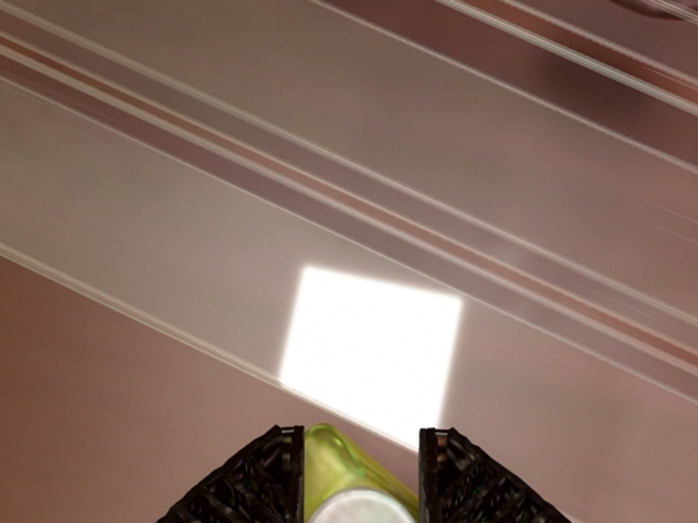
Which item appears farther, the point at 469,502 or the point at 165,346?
the point at 165,346

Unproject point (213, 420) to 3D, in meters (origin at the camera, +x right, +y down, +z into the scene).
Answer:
(-0.032, 0.038, 0.237)

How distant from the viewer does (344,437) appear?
0.534 feet

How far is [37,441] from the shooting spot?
236mm

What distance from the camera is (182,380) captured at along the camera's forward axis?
0.783 feet

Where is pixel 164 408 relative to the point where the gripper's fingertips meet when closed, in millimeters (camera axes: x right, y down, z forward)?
(-46, 2, 95)

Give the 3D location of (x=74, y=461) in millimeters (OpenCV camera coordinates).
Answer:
(-65, 47, 235)

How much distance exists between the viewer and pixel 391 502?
0.414 feet

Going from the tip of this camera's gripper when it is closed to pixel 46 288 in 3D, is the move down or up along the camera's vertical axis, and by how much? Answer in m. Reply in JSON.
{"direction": "up", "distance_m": 0.026}

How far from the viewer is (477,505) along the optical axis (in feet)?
0.405

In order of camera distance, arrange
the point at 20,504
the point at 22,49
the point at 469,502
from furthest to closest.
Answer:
the point at 22,49, the point at 20,504, the point at 469,502

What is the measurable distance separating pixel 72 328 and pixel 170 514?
128 mm

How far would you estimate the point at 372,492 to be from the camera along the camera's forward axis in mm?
127

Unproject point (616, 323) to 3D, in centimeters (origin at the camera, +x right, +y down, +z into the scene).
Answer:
(6.5, 1.5, 24.1)

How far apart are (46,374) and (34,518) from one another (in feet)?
0.110

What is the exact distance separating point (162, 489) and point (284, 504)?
117 millimetres

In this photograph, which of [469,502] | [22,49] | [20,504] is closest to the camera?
[469,502]

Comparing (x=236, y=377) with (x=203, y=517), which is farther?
(x=236, y=377)

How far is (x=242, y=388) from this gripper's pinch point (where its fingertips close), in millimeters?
99

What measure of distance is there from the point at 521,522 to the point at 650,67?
162 mm

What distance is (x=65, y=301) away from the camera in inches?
9.56

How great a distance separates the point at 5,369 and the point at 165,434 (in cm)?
4.2

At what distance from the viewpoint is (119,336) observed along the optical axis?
0.241 metres

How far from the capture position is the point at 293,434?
0.440ft

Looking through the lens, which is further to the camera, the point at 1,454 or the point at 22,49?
the point at 22,49

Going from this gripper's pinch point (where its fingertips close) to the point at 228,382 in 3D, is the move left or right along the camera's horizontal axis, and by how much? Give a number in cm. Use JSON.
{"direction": "left", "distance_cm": 3.1}
